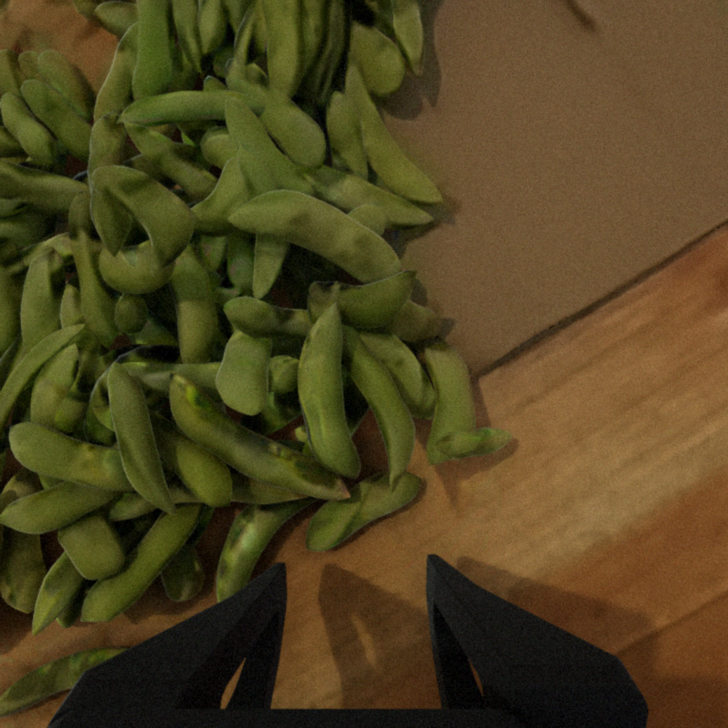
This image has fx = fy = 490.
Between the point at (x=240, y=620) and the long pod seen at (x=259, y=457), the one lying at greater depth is the long pod seen at (x=259, y=457).
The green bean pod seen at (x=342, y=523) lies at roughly 16 centimeters from the camera.
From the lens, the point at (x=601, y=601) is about 17 centimeters away.
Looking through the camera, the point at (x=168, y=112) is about 16 centimeters away.
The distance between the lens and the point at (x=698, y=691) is 17 centimeters.
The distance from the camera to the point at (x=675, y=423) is 18 centimeters.
